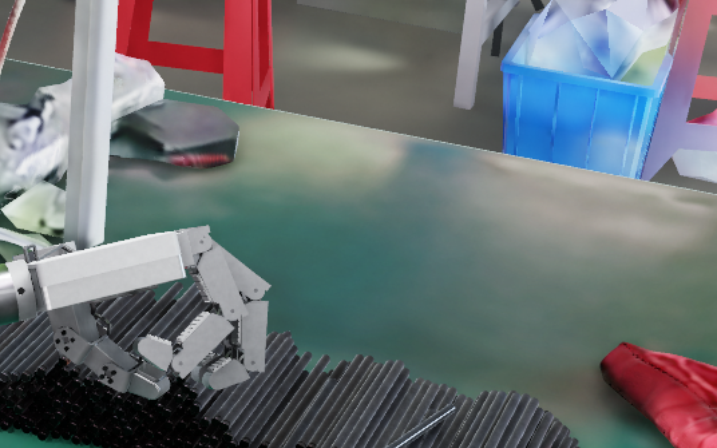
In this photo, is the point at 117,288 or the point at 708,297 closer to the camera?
the point at 117,288

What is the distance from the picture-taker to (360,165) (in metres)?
2.367

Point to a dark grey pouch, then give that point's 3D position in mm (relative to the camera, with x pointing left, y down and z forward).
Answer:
(158, 130), at (219, -102, 2328)

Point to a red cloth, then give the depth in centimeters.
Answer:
(698, 391), 187.3 centimeters

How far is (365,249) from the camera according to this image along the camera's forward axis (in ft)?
7.042

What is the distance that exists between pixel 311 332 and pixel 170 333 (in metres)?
0.229

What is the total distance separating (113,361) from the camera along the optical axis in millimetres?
1560

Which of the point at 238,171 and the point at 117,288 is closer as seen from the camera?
the point at 117,288

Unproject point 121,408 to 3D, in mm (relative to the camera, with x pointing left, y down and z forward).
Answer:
(190, 147, 1698)

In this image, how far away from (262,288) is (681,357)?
52.8 cm

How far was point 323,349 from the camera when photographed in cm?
192.2

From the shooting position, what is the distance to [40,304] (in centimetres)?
146.7

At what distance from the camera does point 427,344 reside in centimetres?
195.4

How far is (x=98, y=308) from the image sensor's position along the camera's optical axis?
70.60 inches

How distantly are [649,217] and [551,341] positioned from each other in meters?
0.368

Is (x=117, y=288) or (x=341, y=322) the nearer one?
(x=117, y=288)

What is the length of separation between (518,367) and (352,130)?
609 millimetres

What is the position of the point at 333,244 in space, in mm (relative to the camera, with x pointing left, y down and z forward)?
(25, 20, 2151)

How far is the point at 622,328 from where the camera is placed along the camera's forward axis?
2032mm
